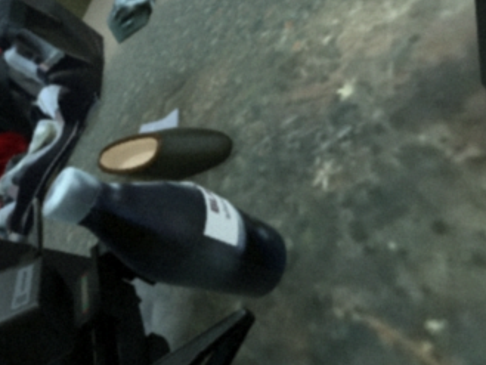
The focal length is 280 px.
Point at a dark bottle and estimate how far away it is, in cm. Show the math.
Position in the image: (203, 256)
Edges: (163, 283), (209, 190)
Size in the image = √((209 - 163)² + (283 - 190)²) = 104 px
Actual size ≈ 6.6 cm
Distance from the camera = focal length × actual size / size in the image = 280 × 6.6 / 104 = 17.8 cm
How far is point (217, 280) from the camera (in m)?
0.196
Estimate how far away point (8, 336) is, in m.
0.126
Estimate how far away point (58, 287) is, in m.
0.175
